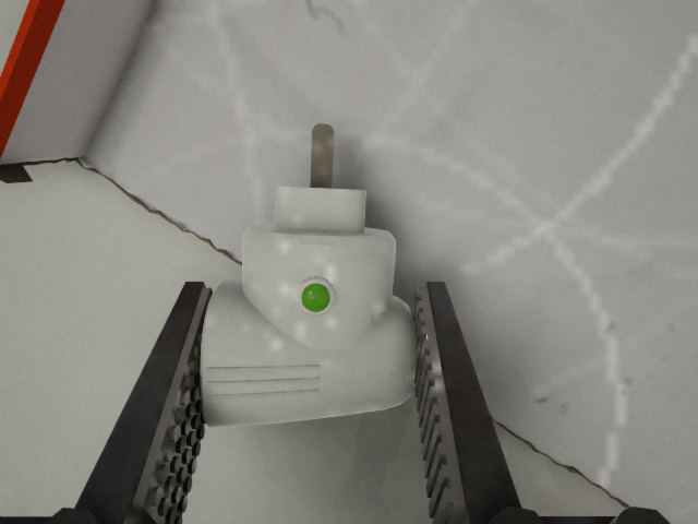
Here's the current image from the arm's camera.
Input: Is the gap between the camera and the white repellent heater located at (312, 357) smaller than 20 cm? (Y/N)
Output: Y
Input: If I'm looking through this camera, how far away is the point at (565, 109)? No need to be exact. Reply in plain English.
Output: 15 cm or so.
Input: Roughly how far is the point at (508, 91) from the white repellent heater located at (312, 357) in the actual scene? No need to be exact. Reply in plain English.
Output: Around 11 cm.
Input: Depth to the point at (579, 297), please. No need to be exact. Reply in plain English.
Output: Maybe 17 cm.
Input: What's the depth of the point at (177, 492) in this frame? No need to be exact. Reply in plain English.
Output: It's roughly 9 cm from the lens.
Input: Tell me the distance from the viewpoint to the point at (28, 249). No need to be exact. Reply in plain English.
Output: About 18 cm.
Input: Can you tell how far the point at (508, 91) is from the camera? No need to be exact. Reply in plain English.
Output: It's 15 cm away.
Input: Roughly how far is the point at (579, 297) from the point at (570, 486) in the actual scene? No need to be exact. Reply in plain English.
Output: approx 8 cm
